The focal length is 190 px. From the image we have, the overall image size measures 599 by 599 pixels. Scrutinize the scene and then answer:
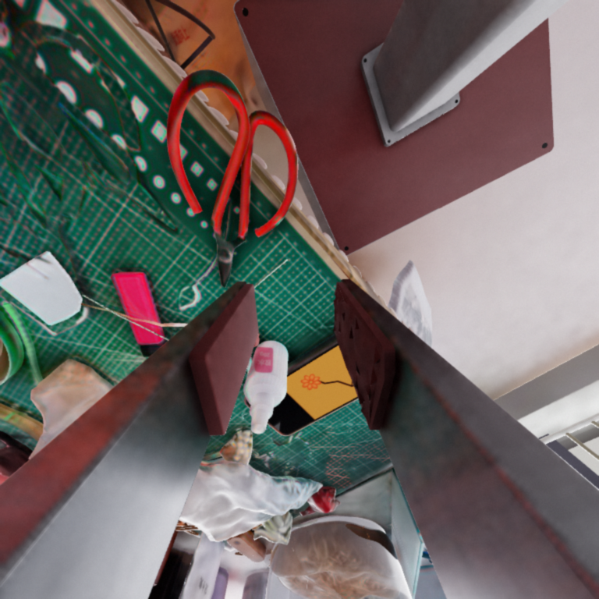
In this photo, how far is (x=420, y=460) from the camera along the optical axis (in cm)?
2.8

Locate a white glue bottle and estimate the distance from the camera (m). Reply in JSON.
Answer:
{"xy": [267, 368], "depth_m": 0.153}

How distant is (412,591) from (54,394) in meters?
0.487

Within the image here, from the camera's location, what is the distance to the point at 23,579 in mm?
13

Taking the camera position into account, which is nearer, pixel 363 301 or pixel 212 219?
pixel 363 301

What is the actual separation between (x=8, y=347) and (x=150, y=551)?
29.2 centimetres

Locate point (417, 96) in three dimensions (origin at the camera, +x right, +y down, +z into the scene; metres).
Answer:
(0.213, -0.367, 0.351)

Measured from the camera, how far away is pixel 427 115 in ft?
1.487

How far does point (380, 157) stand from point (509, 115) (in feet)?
1.014

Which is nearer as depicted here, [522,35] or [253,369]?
[253,369]

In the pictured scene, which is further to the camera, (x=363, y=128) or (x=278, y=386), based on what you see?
(x=363, y=128)

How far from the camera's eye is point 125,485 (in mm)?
21

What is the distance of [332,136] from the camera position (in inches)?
18.76

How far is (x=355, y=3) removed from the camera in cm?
39.8

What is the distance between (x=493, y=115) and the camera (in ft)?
1.523

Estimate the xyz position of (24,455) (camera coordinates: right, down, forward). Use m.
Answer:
(-0.336, 0.191, 0.237)

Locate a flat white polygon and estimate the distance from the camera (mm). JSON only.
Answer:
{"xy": [49, 282], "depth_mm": 164}

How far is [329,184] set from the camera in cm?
51.3

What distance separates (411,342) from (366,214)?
1.919 ft

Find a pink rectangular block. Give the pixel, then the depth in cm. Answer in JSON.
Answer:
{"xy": [134, 283], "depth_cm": 15.8}
